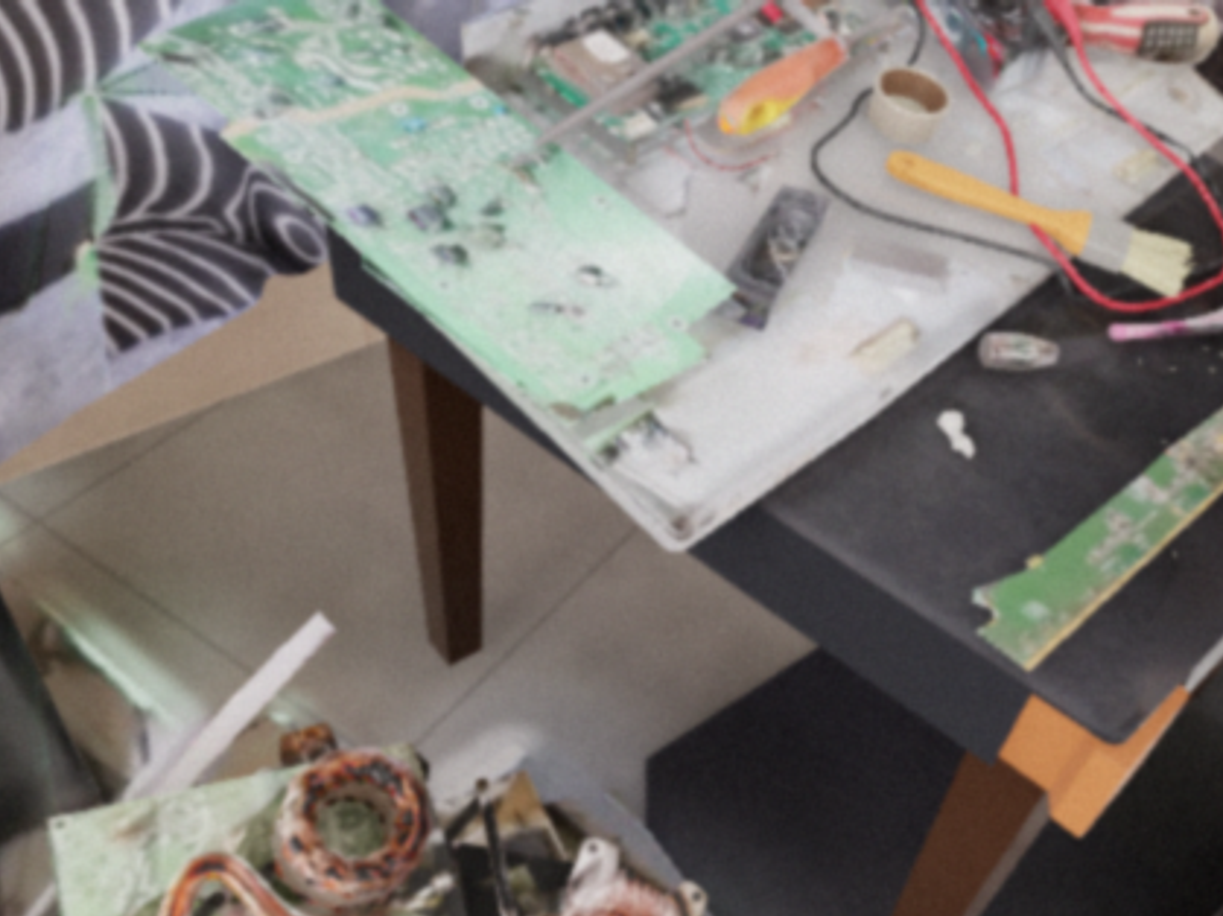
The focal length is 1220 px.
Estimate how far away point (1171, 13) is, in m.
0.787
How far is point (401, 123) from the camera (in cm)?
57.0
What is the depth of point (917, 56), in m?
0.747
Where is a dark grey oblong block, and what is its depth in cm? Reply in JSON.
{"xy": [763, 261], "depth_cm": 58.5}
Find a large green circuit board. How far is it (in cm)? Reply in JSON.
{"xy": [345, 144], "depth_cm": 55.3}
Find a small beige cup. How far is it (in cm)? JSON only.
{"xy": [903, 86], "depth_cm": 72.0}
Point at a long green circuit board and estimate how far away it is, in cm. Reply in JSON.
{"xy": [1093, 555], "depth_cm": 56.1}
